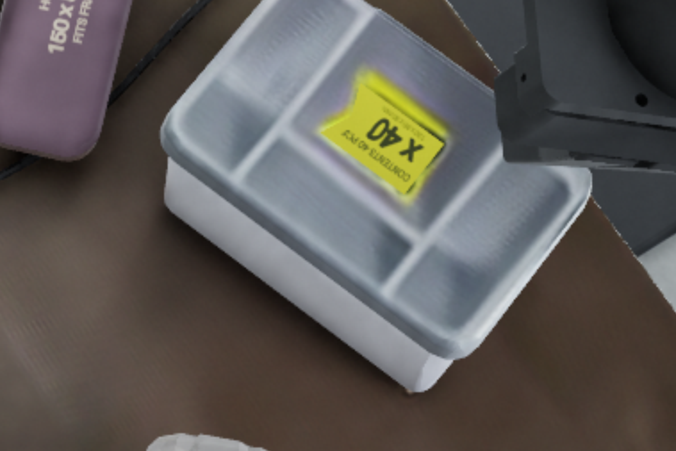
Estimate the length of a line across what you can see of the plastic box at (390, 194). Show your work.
Actual size: about 13.9 cm
Edges: (212, 60), (518, 292)
Size in the image = sqrt((518 - 212)^2 + (292 - 60)^2) = 384 px
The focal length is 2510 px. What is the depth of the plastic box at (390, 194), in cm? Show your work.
Distance = focal length * actual size / size in the image = 2510 * 13.9 / 384 = 90.9 cm
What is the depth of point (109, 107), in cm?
100.3
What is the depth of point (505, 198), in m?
0.911
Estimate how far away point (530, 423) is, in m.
0.970
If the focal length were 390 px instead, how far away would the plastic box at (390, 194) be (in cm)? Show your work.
Distance = focal length * actual size / size in the image = 390 * 13.9 / 384 = 14.1 cm
